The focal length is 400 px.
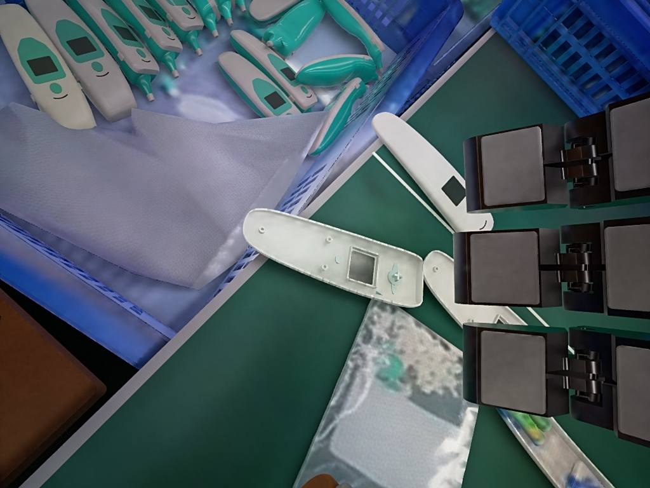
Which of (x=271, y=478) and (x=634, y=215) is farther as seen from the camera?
(x=634, y=215)

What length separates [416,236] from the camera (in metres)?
0.304

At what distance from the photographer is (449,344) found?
0.278 m

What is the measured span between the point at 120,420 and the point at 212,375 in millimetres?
47

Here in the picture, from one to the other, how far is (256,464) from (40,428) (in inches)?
18.54

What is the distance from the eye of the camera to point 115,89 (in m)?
0.405

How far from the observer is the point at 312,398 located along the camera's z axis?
0.768 feet

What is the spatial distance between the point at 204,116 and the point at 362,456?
392mm

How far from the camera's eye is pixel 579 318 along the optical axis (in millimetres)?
344

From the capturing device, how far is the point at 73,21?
40.7 cm

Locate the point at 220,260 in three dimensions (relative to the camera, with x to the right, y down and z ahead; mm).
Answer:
(-108, 17, 411)

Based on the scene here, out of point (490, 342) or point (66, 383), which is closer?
point (490, 342)

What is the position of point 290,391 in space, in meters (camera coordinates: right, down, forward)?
(-0.020, 0.085, 0.230)

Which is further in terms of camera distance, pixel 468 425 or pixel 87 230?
pixel 87 230

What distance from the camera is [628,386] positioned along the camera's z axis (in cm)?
12.0

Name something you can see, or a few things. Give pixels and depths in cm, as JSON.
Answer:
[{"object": "thermometer", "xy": [307, 75], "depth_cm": 48.0}, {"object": "translucent sheet", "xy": [171, 197], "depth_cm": 39.8}]

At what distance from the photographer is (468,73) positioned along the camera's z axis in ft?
1.303

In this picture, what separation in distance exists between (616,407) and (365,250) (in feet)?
0.556
